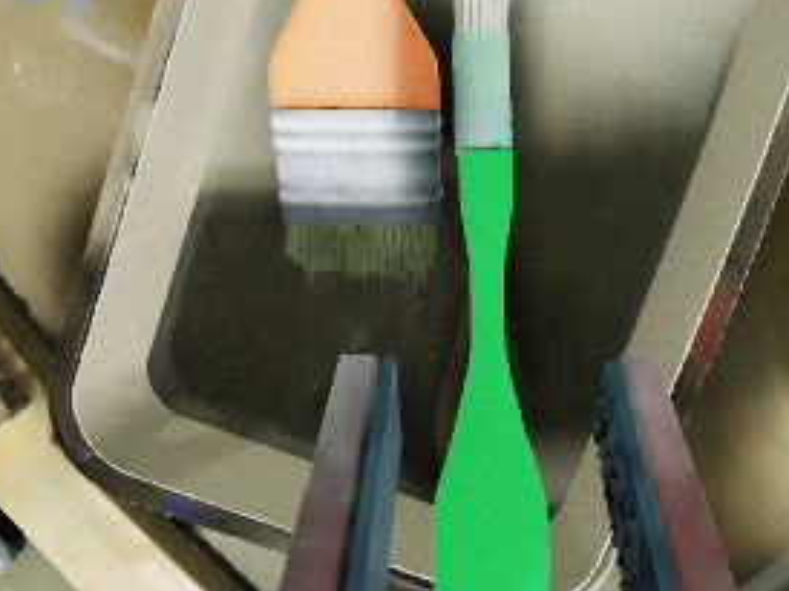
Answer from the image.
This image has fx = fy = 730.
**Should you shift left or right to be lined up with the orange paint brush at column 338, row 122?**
left

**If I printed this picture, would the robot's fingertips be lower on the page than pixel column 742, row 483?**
nope

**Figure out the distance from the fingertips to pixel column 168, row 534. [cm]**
roughly 10.7 centimeters

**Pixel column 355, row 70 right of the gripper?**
nope

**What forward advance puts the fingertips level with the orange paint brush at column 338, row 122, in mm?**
roughly 50 millimeters

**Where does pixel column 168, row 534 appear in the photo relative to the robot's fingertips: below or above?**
below

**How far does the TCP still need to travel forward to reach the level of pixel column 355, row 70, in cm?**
roughly 5.2 centimeters

